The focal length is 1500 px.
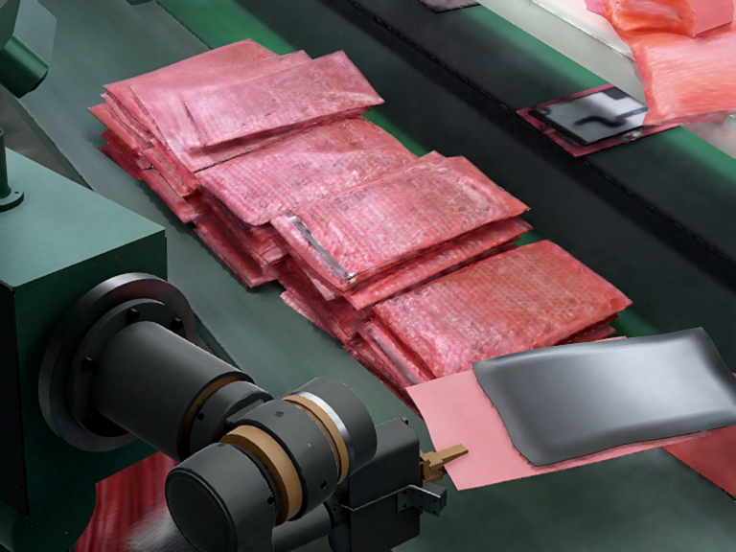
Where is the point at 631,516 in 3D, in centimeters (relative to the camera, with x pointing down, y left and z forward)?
(27.8, -30.4, 173.9)

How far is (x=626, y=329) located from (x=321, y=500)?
0.945 metres

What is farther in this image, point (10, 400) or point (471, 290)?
point (471, 290)

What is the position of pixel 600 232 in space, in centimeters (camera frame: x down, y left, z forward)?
(-6.6, -35.3, 228.2)

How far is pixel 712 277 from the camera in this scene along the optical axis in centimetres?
217.0

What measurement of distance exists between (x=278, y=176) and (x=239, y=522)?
112.2 cm

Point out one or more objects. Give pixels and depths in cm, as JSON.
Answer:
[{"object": "flat pink sheet", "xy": [461, 416], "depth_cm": 167.0}, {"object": "pinkish-red padded pouch", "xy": [410, 206], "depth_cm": 210.4}, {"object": "dark grey pouch", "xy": [675, 377], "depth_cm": 171.7}]

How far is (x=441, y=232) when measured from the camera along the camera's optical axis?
2.055 meters

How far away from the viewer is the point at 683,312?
2093 mm

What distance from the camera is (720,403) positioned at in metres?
1.673

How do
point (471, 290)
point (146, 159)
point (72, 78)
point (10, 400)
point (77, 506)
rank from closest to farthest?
point (10, 400) < point (77, 506) < point (471, 290) < point (146, 159) < point (72, 78)

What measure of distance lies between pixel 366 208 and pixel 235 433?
3.126 feet

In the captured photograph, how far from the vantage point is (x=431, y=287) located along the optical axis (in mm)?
2019

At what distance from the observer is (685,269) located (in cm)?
218.8

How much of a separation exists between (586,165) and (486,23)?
0.605 metres

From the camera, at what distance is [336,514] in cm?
153.0

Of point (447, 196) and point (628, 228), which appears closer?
point (447, 196)

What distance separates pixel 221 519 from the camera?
1141 millimetres
